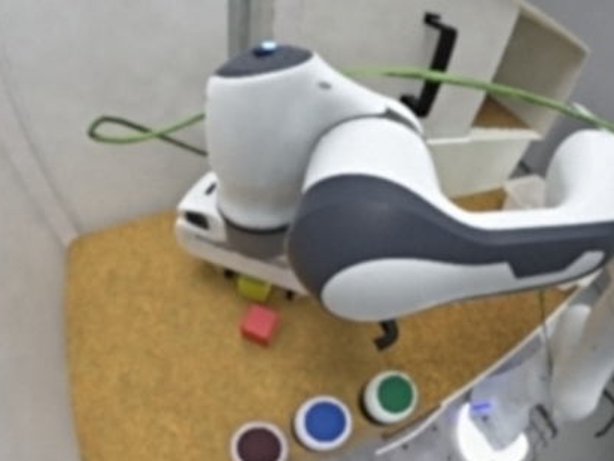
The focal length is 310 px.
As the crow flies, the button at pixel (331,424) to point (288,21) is 501 millimetres.
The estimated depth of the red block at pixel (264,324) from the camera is 349 millimetres.
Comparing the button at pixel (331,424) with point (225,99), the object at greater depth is the button at pixel (331,424).
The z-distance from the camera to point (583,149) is 183 millimetres.
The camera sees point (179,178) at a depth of 455 millimetres.
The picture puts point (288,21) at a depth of 377 millimetres.
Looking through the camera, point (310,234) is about 157 millimetres away.
